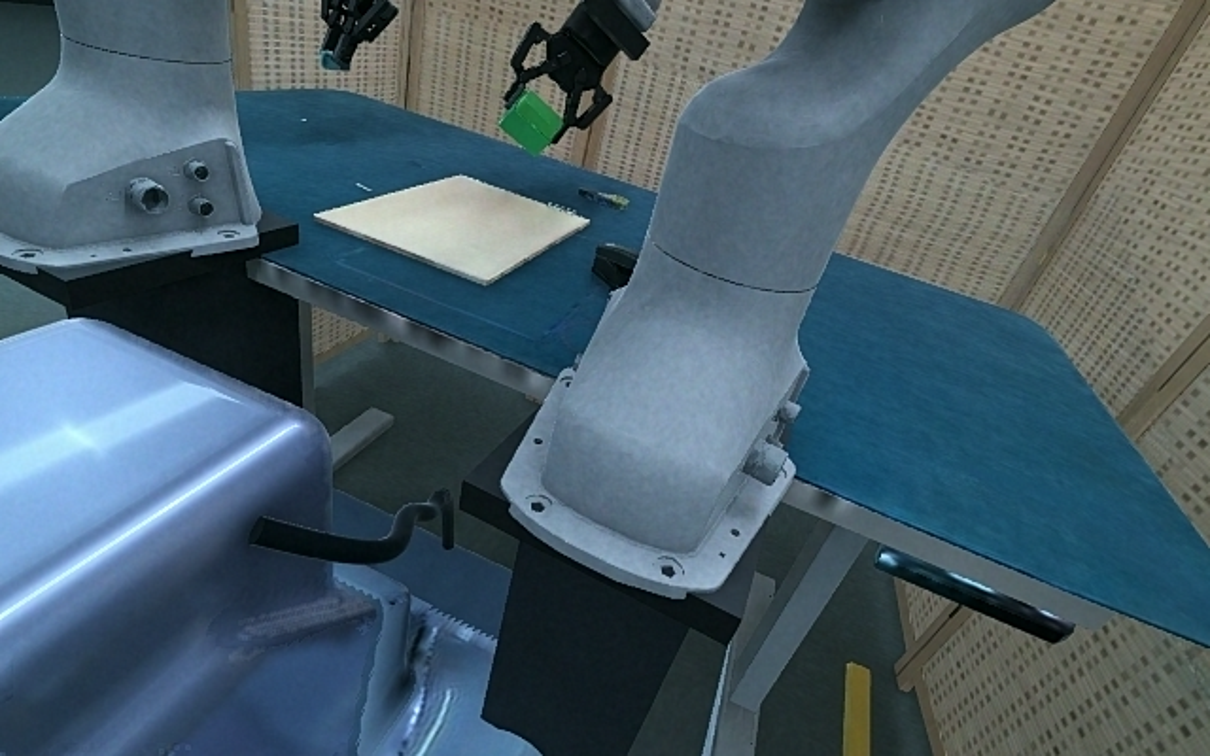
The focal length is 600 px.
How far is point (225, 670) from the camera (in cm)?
30.9
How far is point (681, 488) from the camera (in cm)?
31.2
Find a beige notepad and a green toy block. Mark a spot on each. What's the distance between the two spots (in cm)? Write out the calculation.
Beige notepad: pixel (420, 222), depth ≈ 70.0 cm
Green toy block: pixel (532, 120), depth ≈ 76.9 cm
Difference across the image ≈ 19.3 cm
Depth difference = 76.9 − 70.0 = 6.9 cm
Straight-line distance = √(difference across the image² + depth difference²) = √(19.3² + 6.9²) = 20.5 cm
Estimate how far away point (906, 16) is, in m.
0.277
